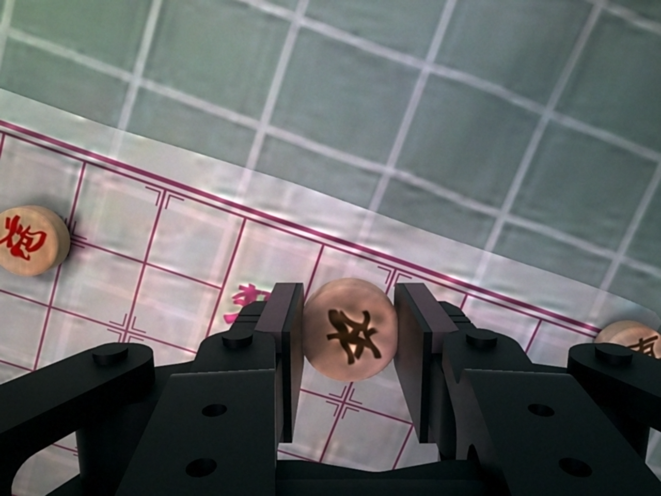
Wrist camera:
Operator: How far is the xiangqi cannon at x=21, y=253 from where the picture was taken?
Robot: I'd say 17.2 centimetres.
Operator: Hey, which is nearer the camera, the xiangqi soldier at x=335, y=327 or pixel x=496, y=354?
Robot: Pixel x=496, y=354 is closest.
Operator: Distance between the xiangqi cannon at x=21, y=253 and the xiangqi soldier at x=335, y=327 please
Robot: About 12.6 centimetres apart.
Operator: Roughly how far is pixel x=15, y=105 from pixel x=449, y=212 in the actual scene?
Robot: roughly 16.3 centimetres
